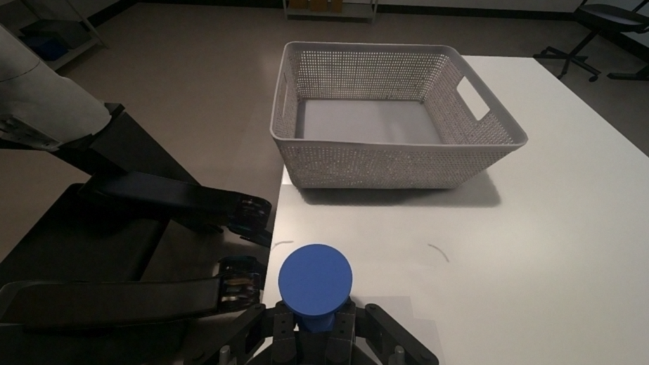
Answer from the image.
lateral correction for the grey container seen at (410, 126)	right by 20.4 cm
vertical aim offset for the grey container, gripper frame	up by 25.8 cm
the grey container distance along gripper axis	22.7 cm
